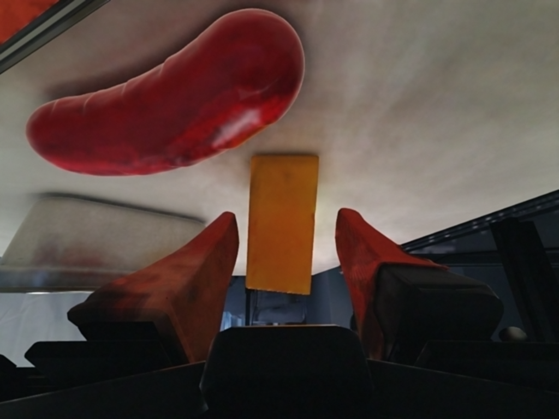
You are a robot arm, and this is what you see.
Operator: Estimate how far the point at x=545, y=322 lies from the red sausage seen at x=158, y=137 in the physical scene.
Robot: Approximately 40.7 cm.
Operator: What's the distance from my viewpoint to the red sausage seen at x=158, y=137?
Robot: Approximately 6.1 cm.
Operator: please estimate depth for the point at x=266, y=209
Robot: Approximately 11.6 cm.
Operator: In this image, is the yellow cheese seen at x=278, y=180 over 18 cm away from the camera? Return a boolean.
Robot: False
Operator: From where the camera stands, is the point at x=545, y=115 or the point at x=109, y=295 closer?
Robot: The point at x=109, y=295.
